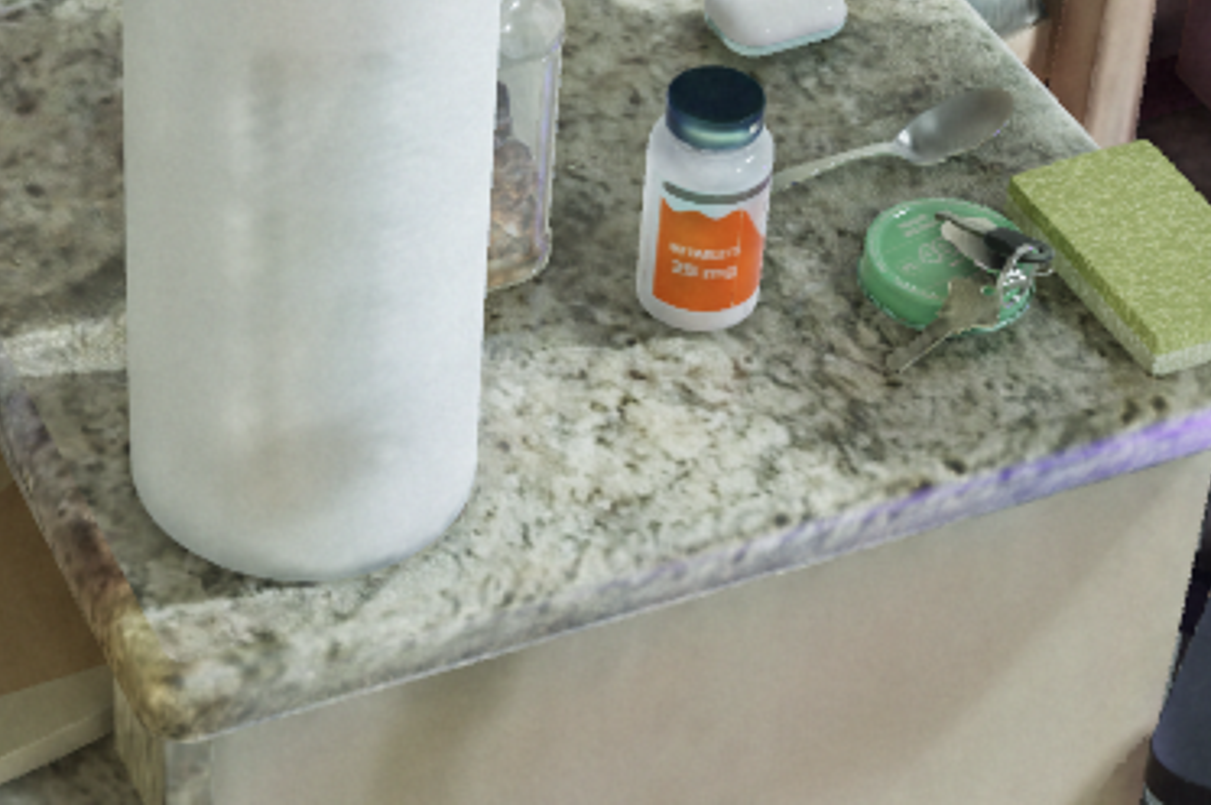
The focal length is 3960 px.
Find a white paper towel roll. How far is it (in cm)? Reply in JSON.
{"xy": [316, 99], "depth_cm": 136.4}
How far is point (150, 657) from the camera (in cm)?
146.9
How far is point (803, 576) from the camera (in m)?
1.601
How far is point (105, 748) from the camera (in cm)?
157.8
